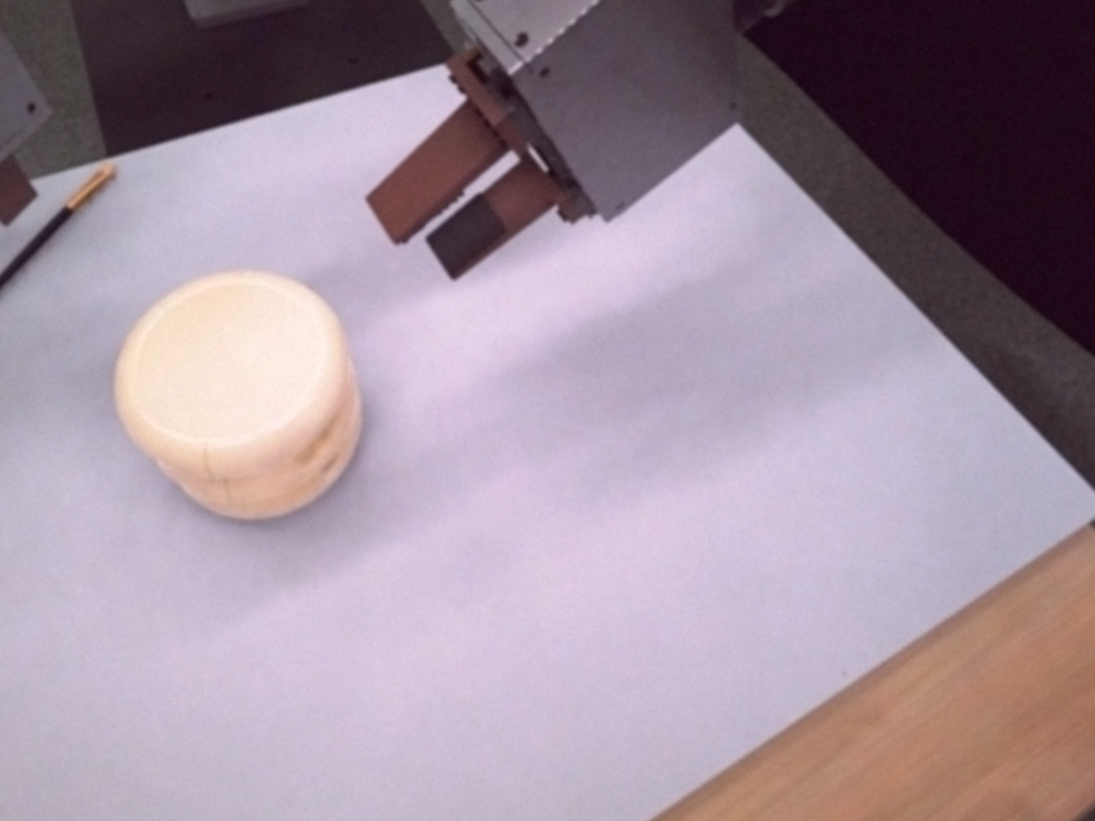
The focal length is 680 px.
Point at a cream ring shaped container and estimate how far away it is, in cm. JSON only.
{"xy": [216, 415], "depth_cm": 29.0}
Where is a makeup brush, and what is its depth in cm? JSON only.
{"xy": [72, 205], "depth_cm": 45.9}
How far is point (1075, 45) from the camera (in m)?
1.020
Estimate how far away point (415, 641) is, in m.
0.337
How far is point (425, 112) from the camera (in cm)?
53.1
